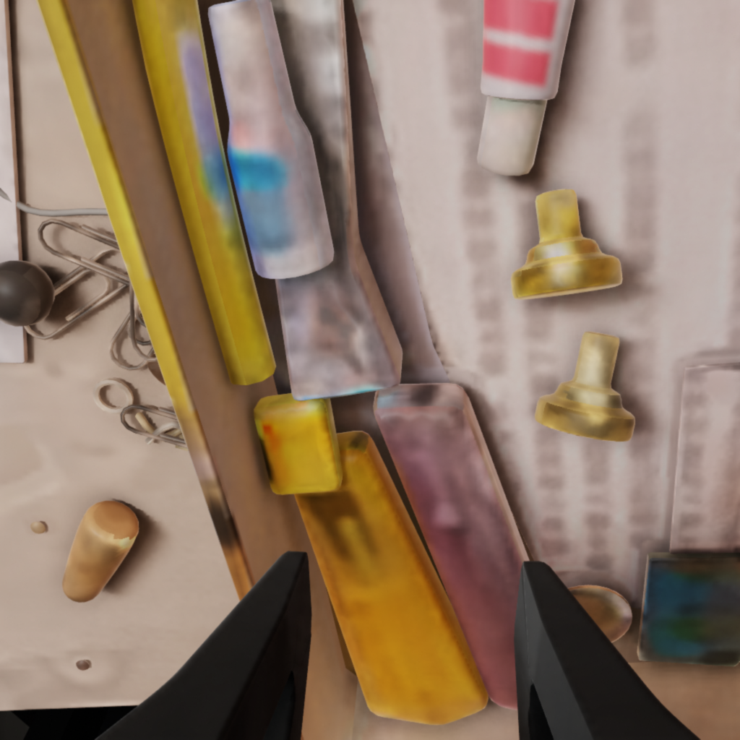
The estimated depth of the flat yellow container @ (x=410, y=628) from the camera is 17.3 cm.
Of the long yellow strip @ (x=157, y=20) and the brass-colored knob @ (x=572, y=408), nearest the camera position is the long yellow strip.
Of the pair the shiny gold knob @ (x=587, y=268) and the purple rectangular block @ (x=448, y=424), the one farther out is the purple rectangular block.
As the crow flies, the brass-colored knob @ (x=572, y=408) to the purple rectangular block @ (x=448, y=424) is 2.2 cm.
